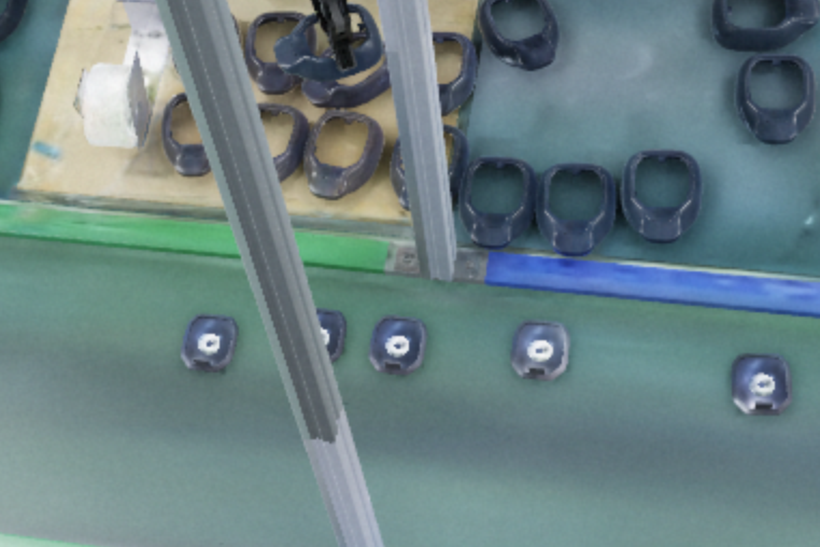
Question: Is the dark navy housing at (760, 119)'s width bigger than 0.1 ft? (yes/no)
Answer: Yes

